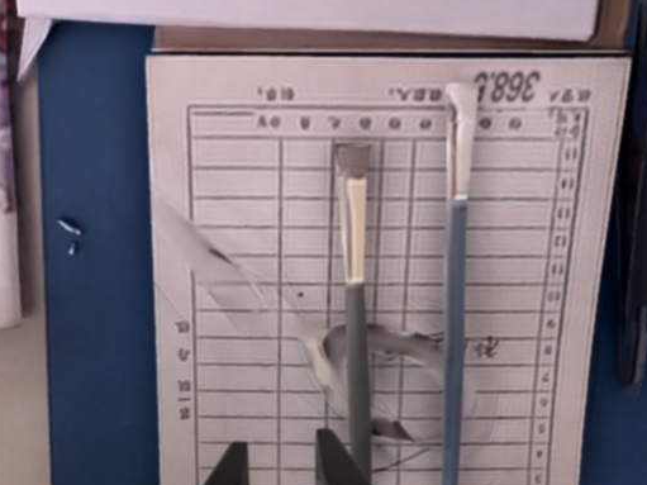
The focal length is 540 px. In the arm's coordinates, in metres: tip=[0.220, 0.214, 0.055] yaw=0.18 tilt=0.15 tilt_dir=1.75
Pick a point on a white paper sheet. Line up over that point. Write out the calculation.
White paper sheet: pixel (38, 34)
Going straight down, the gripper lands at: (281, 351)
Error right in the image ≈ -0.062 m
Error up in the image ≈ 0.088 m
Image right, in the arm's axes = (cos(yaw), sin(yaw)) = (cos(0.18), sin(0.18)) = (0.984, 0.179)
Image up, in the arm's axes = (-sin(yaw), cos(yaw)) = (-0.179, 0.984)
Move = error right × image right + error up × image up = -0.062 × (0.984, 0.179) + 0.088 × (-0.179, 0.984) = (-0.077, 0.075) m
Goal = tip + move = (0.220, 0.214) + (-0.077, 0.075) = (0.143, 0.289) m
Length of the move = √((-0.077)² + 0.075²) = 0.107 m
Already lined up (within 0.02 m)? 0.107 ≥ 0.02, so no
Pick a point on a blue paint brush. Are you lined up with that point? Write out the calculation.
Blue paint brush: pixel (457, 189)
Going straight down, the gripper lands at: (281, 351)
Error right in the image ≈ 0.046 m
Error up in the image ≈ 0.047 m
Image right, in the arm's axes = (cos(yaw), sin(yaw)) = (cos(0.18), sin(0.18)) = (0.984, 0.179)
Image up, in the arm's axes = (-sin(yaw), cos(yaw)) = (-0.179, 0.984)
Move = error right × image right + error up × image up = 0.046 × (0.984, 0.179) + 0.047 × (-0.179, 0.984) = (0.037, 0.054) m
Goal = tip + move = (0.220, 0.214) + (0.037, 0.054) = (0.257, 0.268) m
Length of the move = √(0.037² + 0.054²) = 0.065 m
Lined up (within 0.02 m)? 0.065 ≥ 0.02, so no
